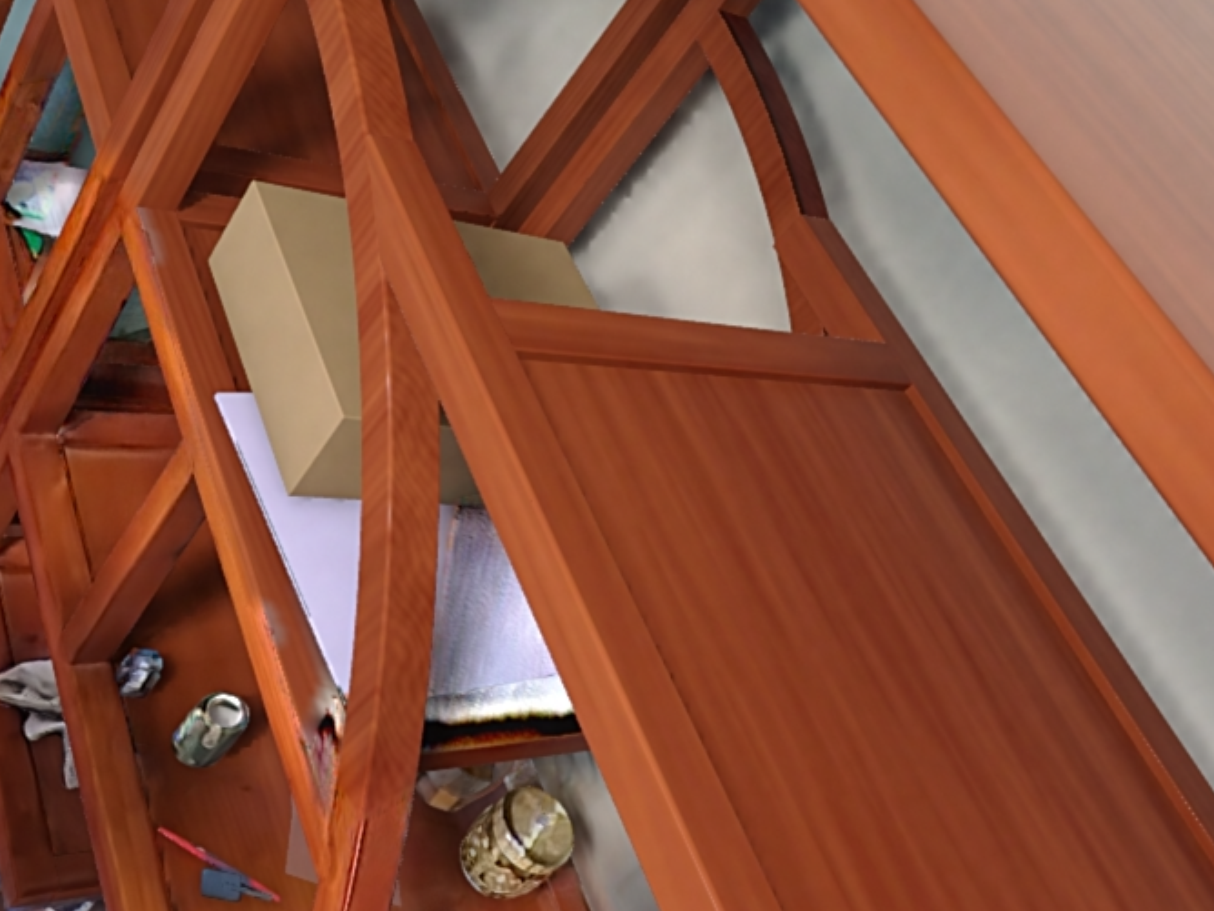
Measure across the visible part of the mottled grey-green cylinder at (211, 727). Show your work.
True size ≈ 5.8 cm
Edges: (182, 761), (239, 696)
Apparent size = sqrt((239 - 182)^2 + (761 - 696)^2) = 86 px
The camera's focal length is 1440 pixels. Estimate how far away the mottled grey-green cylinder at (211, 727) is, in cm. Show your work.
Distance from the camera = focal length * true size / apparent size = 1440 * 5.8 / 86 = 97.1 cm
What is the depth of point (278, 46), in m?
1.140
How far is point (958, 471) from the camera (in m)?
0.791
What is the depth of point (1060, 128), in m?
0.438
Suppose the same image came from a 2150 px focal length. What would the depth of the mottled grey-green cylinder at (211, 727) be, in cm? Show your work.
Distance from the camera = focal length * true size / apparent size = 2150 * 5.8 / 86 = 145.0 cm
